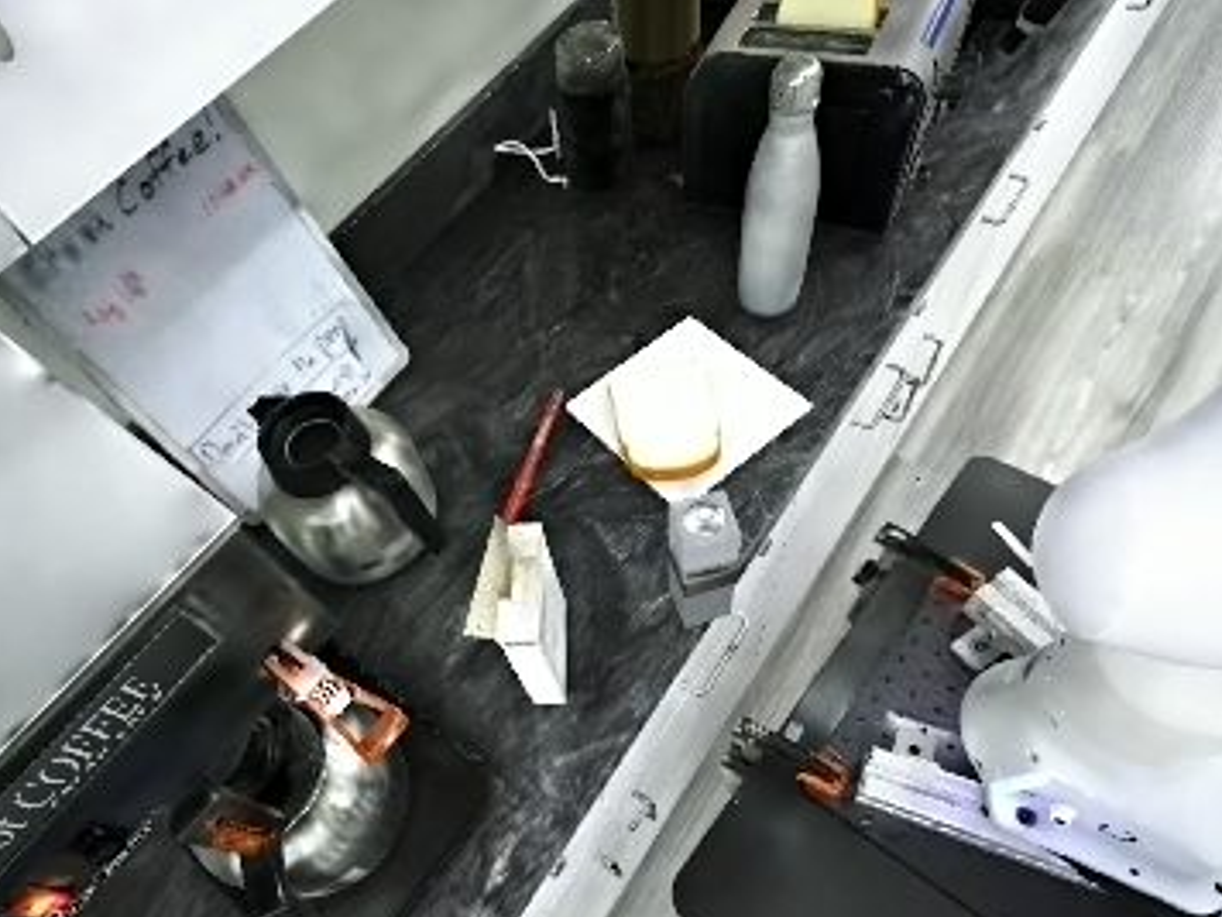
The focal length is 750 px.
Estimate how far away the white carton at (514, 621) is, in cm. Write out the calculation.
Actual span ≈ 11.7 cm
Edge pixels: (514, 525), (514, 673)
Span in the image = 673 - 525 = 148 px
Distance = focal length * actual span / span in the image = 750 * 11.7 / 148 = 59.3 cm
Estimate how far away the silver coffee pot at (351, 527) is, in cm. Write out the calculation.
Actual span ≈ 19.6 cm
Edge pixels: (313, 392), (373, 583)
Span in the image = sqrt((373 - 313)^2 + (583 - 392)^2) = 200 px
Distance = focal length * actual span / span in the image = 750 * 19.6 / 200 = 73.5 cm
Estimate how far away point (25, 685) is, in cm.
26.0
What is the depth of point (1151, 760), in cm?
48.5
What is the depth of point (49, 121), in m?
0.35
